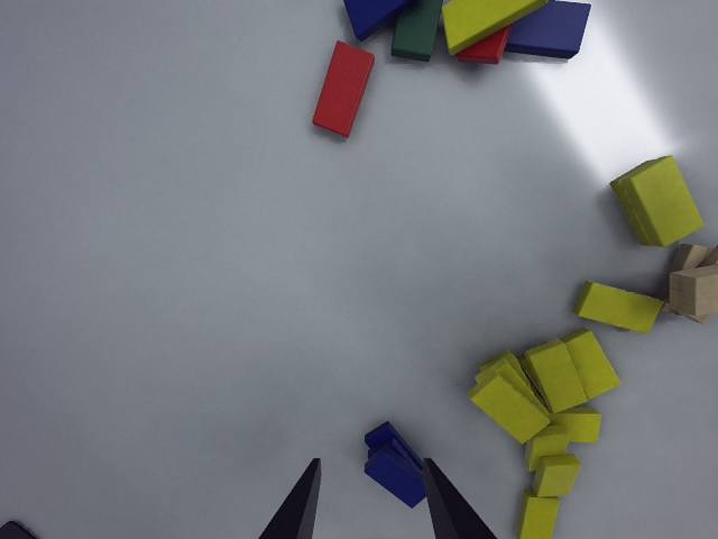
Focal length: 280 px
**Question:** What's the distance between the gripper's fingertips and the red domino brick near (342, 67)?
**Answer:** About 18.5 centimeters.

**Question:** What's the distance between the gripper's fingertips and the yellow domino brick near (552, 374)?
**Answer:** About 12.7 centimeters.

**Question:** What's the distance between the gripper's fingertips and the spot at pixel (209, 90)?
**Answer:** About 20.7 centimeters.

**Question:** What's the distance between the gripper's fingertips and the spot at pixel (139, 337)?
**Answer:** About 18.7 centimeters.

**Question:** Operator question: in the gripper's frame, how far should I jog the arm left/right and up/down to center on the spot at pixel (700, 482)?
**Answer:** Right: 22.8 centimeters, down: 9.3 centimeters.

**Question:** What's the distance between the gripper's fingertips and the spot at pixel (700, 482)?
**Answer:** About 25.4 centimeters.

